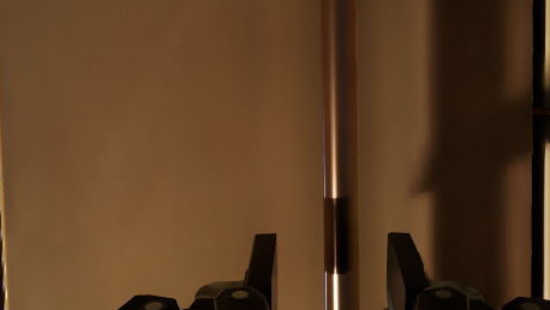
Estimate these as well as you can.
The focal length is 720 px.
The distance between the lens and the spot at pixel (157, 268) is 23.0 centimeters.
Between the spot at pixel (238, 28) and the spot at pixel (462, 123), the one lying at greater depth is the spot at pixel (462, 123).
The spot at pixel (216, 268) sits 23.7 centimeters from the camera.
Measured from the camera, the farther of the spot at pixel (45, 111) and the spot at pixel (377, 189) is the spot at pixel (377, 189).
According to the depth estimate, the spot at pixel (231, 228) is 23.8 centimeters from the camera.
